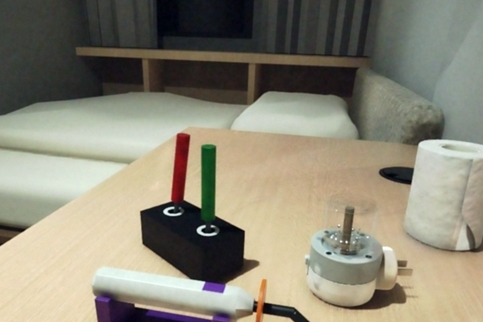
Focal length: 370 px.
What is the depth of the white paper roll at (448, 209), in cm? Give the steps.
Actual size ≈ 11.8 cm
Opposite edges: (441, 248), (463, 141)
Size in pixels = √((463 - 441)² + (248 - 141)²) = 109 px
Depth = focal length × actual size / size in pixels = 370 × 11.8 / 109 = 40.1 cm
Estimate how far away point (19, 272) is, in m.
0.331
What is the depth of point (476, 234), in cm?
37.8
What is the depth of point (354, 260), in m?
0.283
